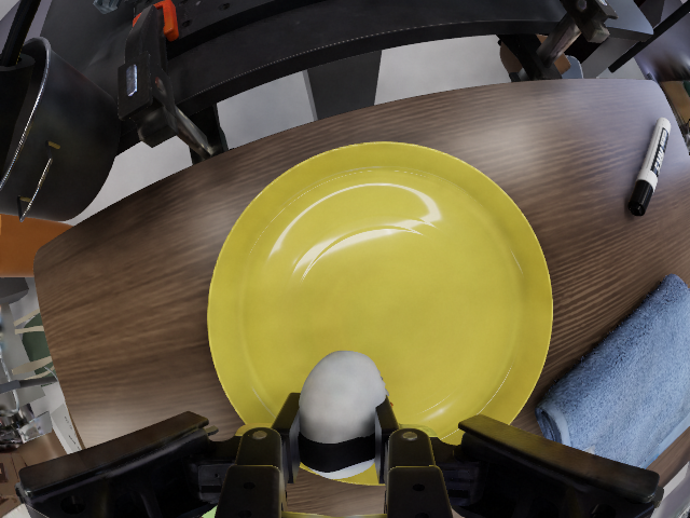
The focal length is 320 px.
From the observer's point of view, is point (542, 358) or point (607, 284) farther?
point (607, 284)

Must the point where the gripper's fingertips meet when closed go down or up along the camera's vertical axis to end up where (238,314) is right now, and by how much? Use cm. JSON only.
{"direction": "up", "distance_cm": 3.5}

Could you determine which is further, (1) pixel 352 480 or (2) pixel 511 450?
(1) pixel 352 480

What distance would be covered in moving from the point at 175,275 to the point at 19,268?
862mm

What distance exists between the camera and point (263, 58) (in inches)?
5.61

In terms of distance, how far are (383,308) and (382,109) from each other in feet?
0.380

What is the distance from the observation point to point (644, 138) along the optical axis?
0.567ft

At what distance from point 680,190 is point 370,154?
30.6 centimetres

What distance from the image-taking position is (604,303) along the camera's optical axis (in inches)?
6.57

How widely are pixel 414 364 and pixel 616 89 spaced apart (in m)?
0.289

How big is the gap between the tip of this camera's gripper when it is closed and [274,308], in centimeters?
6.6

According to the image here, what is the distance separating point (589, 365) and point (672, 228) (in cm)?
16.6

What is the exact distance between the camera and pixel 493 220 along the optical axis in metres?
0.163

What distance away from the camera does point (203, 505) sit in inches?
2.58

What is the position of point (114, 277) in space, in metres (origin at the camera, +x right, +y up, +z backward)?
(-0.153, -0.013, -0.170)

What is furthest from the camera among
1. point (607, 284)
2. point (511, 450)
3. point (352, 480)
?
point (607, 284)

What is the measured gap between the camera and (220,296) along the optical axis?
153 millimetres

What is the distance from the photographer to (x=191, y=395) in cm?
16.6

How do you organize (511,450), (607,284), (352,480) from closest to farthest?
(511,450), (352,480), (607,284)

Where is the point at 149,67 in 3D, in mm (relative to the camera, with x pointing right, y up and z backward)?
(-84, 82, -100)

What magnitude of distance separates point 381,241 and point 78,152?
0.165 m

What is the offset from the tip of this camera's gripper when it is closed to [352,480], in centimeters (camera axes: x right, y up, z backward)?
(0.7, -5.5, -1.9)

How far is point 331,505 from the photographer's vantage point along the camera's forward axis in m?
0.162

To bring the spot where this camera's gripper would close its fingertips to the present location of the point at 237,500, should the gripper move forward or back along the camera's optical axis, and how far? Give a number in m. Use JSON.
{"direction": "back", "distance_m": 0.079}

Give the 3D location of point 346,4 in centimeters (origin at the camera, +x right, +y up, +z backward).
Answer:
(0.1, 15.0, -14.4)

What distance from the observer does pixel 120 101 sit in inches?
3.81
